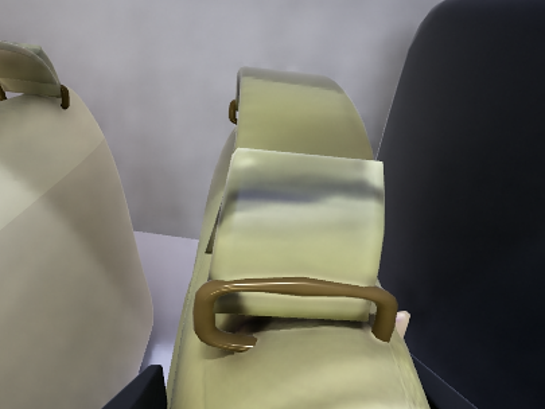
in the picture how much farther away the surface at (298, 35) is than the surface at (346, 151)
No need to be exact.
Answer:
Roughly 26 cm
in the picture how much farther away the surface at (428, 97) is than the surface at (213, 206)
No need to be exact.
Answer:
Roughly 9 cm
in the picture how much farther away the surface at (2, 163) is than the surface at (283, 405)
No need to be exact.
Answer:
Roughly 9 cm
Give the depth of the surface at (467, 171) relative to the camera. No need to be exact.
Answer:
Roughly 19 cm
